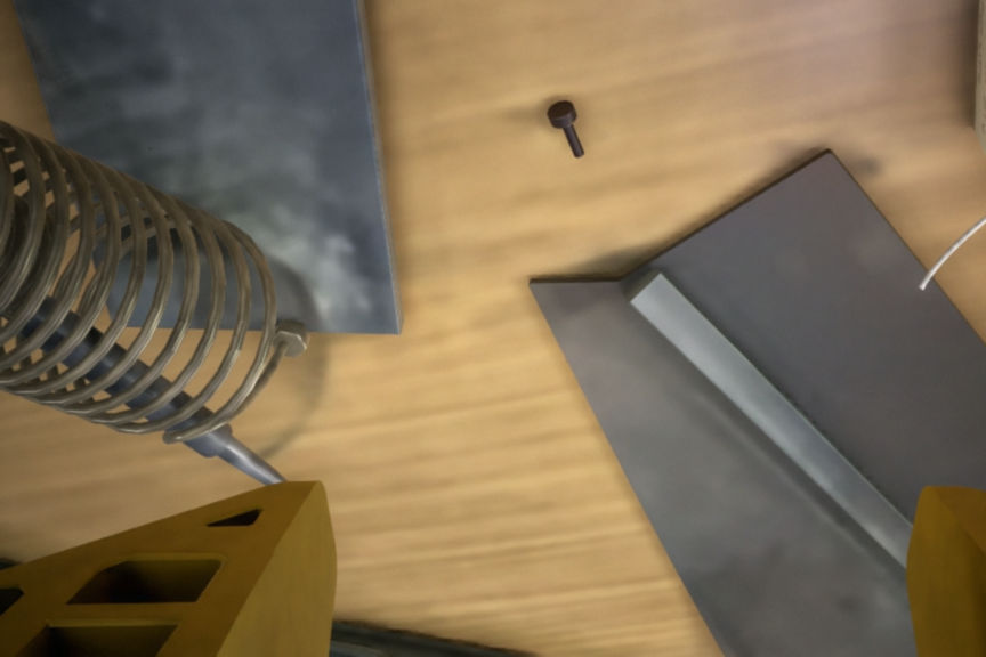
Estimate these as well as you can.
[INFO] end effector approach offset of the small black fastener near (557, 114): 12.9 cm
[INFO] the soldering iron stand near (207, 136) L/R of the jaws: Left
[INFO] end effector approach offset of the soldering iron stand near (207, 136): 12.9 cm
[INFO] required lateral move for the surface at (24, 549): Left
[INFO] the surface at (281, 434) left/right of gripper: Left
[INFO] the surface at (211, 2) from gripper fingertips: 14.9 cm
